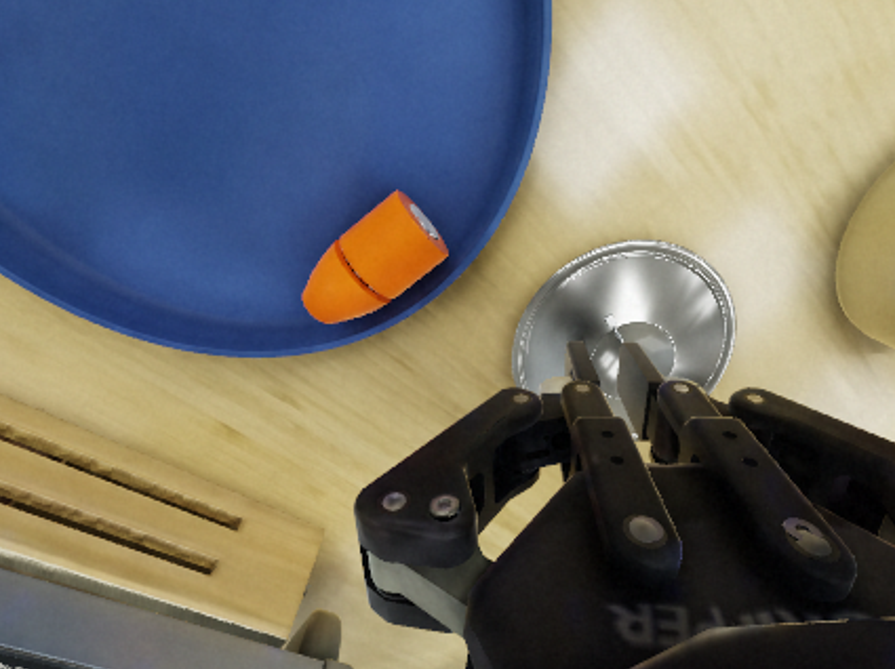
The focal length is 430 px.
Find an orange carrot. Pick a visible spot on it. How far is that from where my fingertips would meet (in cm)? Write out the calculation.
Where the fingertips would meet: pixel (602, 364), depth ~ 17.0 cm
Orange carrot: pixel (382, 276), depth ~ 16.6 cm
Ahead = object depth - fingertip depth = 16.6 - 17.0 = -0.4 cm
Right of the fingertips ~ -8.6 cm
Down from the fingertips ~ -3.4 cm
Straight-line distance = sqrt(ahead**2 + right**2 + down**2) = sqrt((-0.4)**2 + (-8.6)**2 + (-3.4)**2) = 9.3 cm
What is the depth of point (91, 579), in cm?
17.6
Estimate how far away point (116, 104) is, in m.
0.161
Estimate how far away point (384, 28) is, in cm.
15.9
